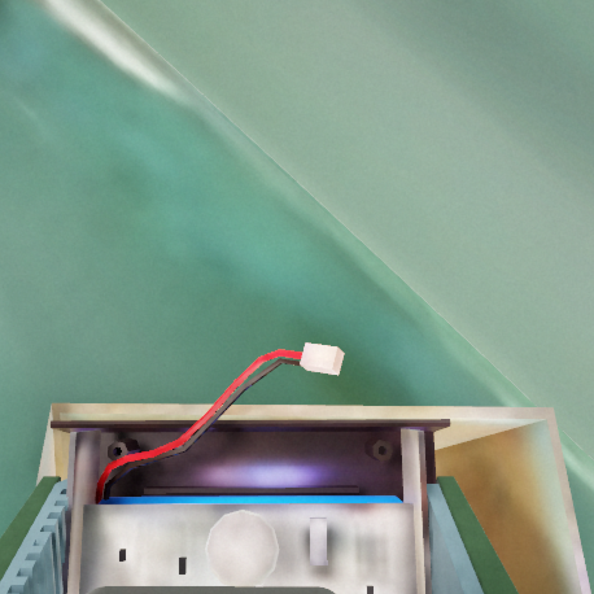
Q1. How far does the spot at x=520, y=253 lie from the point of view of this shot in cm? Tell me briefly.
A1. Roughly 33.7 cm from the viewpoint.

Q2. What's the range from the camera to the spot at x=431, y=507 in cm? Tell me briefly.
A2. The spot at x=431, y=507 sits about 14.0 cm away.

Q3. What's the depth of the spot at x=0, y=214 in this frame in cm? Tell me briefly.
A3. The spot at x=0, y=214 sits about 30.8 cm away.

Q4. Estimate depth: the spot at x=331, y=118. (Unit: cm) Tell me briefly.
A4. I'd say 34.4 cm.

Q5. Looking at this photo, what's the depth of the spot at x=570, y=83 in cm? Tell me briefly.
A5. Estimated at 35.3 cm.

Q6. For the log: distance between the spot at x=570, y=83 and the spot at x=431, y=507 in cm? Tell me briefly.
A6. Just about 28.0 cm.

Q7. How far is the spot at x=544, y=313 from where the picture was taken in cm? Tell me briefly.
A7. The depth is 33.3 cm.

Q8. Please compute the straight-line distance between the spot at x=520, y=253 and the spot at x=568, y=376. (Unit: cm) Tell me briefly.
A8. About 5.9 cm apart.

